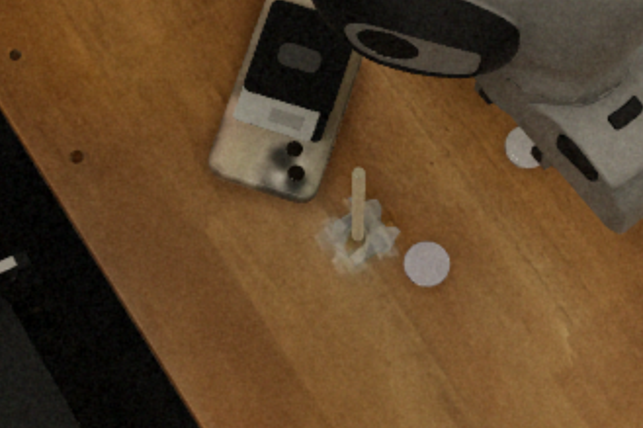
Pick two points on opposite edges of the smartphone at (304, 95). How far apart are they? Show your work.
Real span ≈ 7.3 cm
Endpoints: (238, 71), (345, 110)
Apparent span = sqrt((345 - 238)^2 + (110 - 71)^2) = 114 px
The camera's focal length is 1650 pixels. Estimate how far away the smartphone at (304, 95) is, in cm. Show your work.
Depth = focal length * real span / apparent span = 1650 * 7.3 / 114 = 105.7 cm
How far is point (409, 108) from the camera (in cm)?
108.0
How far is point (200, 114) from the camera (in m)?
1.064
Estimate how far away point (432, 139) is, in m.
1.074
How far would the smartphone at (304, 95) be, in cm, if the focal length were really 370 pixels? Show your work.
Depth = focal length * real span / apparent span = 370 * 7.3 / 114 = 23.7 cm
